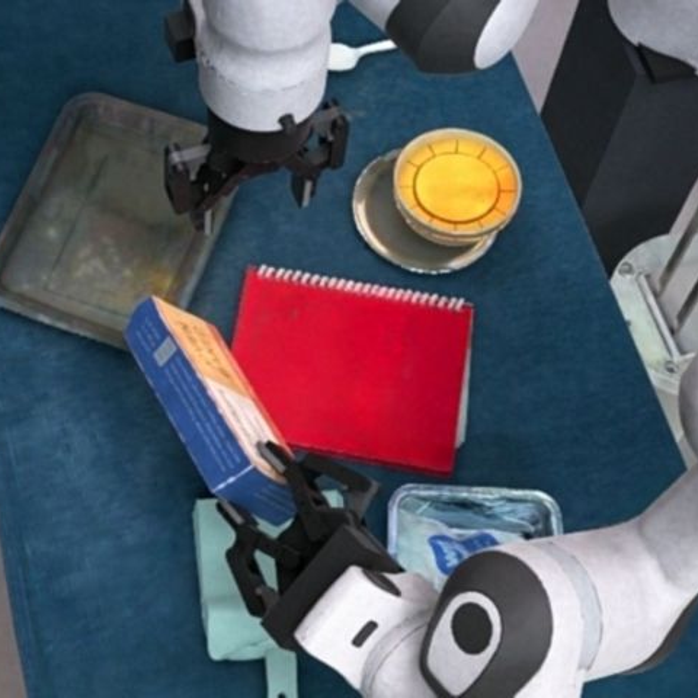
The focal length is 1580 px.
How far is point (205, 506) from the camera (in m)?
1.350
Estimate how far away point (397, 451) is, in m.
1.381
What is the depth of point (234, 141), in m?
1.109
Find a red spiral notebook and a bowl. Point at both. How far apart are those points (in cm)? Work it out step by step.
Red spiral notebook: pixel (333, 345), depth ~ 143.1 cm
Bowl: pixel (399, 198), depth ~ 145.4 cm
Offset across the image ~ 14.8 cm
Depth offset = 145.4 - 143.1 = 2.3 cm
Straight-line distance = sqrt(offset across the image**2 + depth offset**2) = sqrt(14.8**2 + 2.3**2) = 15.0 cm
